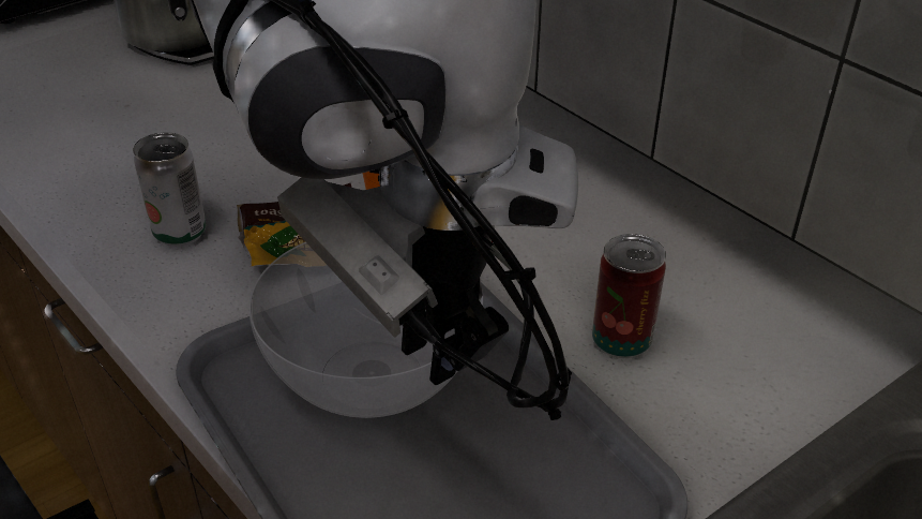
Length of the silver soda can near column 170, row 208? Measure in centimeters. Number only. 11.4
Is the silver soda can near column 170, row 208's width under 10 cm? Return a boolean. True
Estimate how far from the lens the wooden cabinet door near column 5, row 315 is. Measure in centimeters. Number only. 167.8
